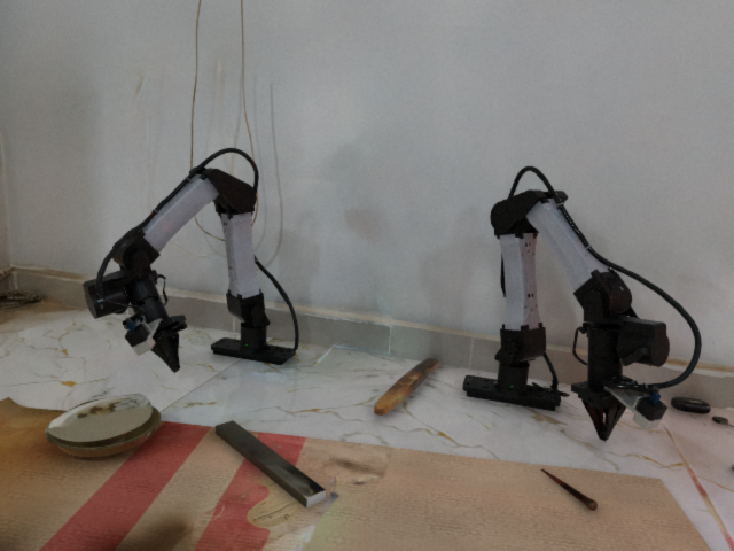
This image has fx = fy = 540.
<question>how far away is the shallow round dish at <99, 423> from the camera in this shot
Say it as you would aloud.</question>
<answer>Eight hundred fifty-seven millimetres</answer>
<question>how far away is the brown wooden handle at <412, 382> from the camera in this shot
Say it as you would aloud.</question>
<answer>One thousand one hundred fifty-one millimetres</answer>
<question>how far away is the surface at <304, 481> from the camera in this shot
Say it as you would aloud.</question>
<answer>Seven hundred ninety-one millimetres</answer>
<question>how far away is the dark bar at <299, 493> from the camera in this shot
Say it as you would aloud.</question>
<answer>Seven hundred sixty-three millimetres</answer>
